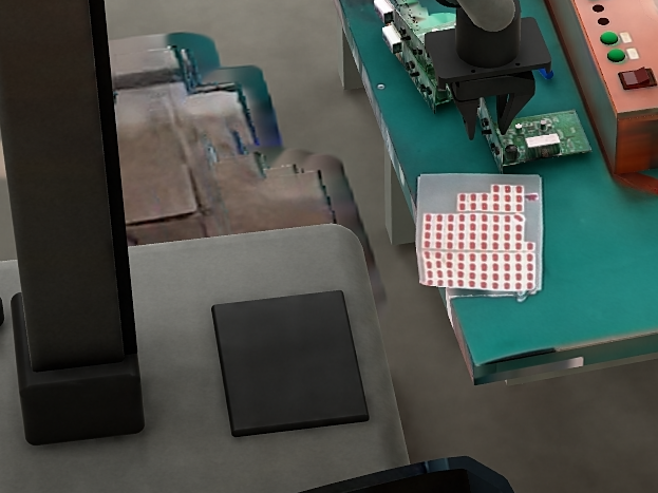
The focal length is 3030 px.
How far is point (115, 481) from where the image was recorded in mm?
3204

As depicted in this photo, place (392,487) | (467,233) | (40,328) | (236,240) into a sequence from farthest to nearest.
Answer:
(236,240) > (40,328) > (392,487) > (467,233)

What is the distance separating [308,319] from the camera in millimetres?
3362

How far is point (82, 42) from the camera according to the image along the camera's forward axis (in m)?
2.904

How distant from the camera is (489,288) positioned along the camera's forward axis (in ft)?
8.580

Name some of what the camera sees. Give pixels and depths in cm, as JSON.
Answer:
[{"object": "sticker sheet", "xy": [455, 232], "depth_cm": 266.8}, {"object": "green circuit board", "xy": [518, 140], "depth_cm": 273.8}]

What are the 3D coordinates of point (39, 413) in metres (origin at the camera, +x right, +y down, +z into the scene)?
(-0.307, 0.177, 3.206)

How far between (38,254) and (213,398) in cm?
30.7

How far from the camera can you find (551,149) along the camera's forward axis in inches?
107.01

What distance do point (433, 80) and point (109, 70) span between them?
1.125 ft

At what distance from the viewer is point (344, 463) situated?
3.215 metres

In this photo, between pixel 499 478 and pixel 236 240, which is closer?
pixel 499 478

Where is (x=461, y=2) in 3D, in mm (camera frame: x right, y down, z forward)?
(112, -207, 2573)

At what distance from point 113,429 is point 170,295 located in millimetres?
223

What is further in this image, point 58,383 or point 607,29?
point 58,383

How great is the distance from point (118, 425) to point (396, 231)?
0.616m

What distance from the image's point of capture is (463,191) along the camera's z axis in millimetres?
2706

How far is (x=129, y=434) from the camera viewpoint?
3.251m
